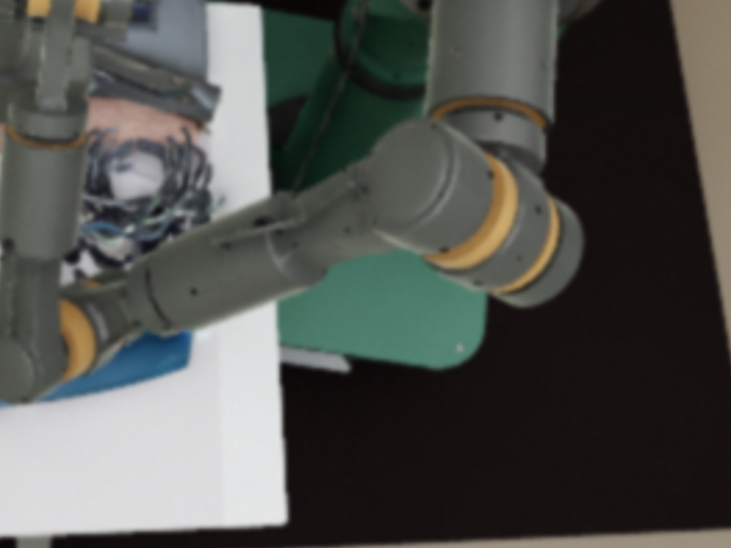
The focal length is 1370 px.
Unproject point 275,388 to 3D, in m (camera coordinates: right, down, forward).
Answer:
(-0.086, 0.109, 1.325)

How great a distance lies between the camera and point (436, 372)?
2145 millimetres

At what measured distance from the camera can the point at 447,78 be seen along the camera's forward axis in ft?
3.195

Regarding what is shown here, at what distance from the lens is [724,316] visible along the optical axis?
2.288 meters

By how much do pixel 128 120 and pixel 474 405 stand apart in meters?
0.941

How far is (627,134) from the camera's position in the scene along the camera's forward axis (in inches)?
92.77

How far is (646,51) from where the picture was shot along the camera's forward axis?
2419 millimetres

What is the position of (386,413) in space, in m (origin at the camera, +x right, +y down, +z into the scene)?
(0.031, 0.211, 2.106)

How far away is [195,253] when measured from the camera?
995mm

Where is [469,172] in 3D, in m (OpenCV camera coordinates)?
(0.068, -0.066, 0.892)

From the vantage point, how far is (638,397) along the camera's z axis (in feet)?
7.247

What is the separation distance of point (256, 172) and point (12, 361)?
418 mm

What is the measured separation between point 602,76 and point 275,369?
124.3 centimetres

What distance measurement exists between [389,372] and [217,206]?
84.0cm

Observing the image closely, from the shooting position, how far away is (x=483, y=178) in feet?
2.964

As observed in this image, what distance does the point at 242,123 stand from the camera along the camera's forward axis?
4.601 ft
